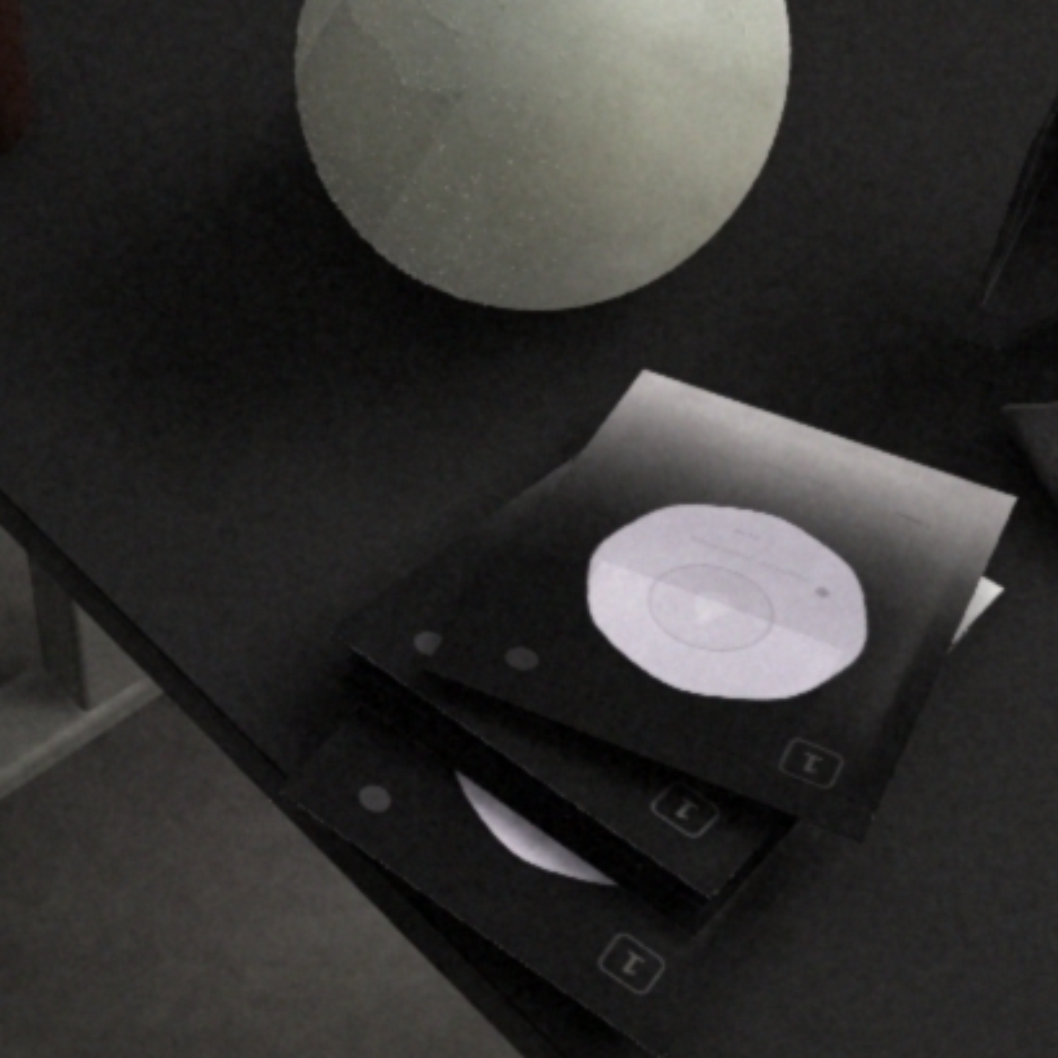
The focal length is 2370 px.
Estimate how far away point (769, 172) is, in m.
0.896
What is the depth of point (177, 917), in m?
1.634
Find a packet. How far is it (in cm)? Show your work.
Location: (748, 637)
Endpoints: (548, 498), (946, 654)
Span in pixels = √((946 - 548)² + (654 - 498)²) = 427 px
Real span ≈ 13.1 cm
Distance = focal length · real span / span in pixels = 2370 · 13.1 / 427 = 72.7 cm
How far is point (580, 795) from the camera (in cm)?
67.9
